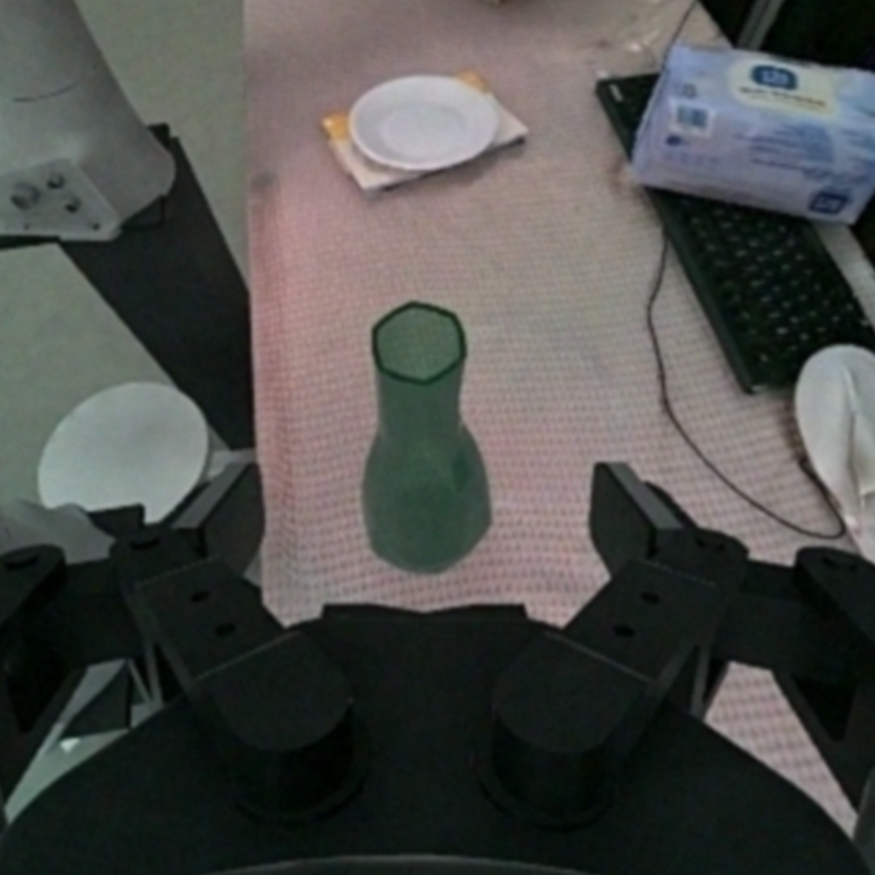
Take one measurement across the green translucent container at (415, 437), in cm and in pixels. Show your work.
Physical size ≈ 6.1 cm
Edges: (371, 437), (475, 437)
Size in the image = 475 - 371 = 104 px
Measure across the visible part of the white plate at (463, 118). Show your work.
Physical size ≈ 17.3 cm
Edges: (350, 123), (496, 123)
Size in the image = 496 - 350 = 146 px
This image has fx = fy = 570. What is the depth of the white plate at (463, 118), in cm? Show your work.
Distance = focal length × physical size / size in the image = 570 × 17.3 / 146 = 67.5 cm
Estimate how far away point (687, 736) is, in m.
0.063
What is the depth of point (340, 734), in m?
0.055
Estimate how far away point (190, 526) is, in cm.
11.0
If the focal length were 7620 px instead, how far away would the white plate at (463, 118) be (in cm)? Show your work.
Distance = focal length × physical size / size in the image = 7620 × 17.3 / 146 = 902.9 cm
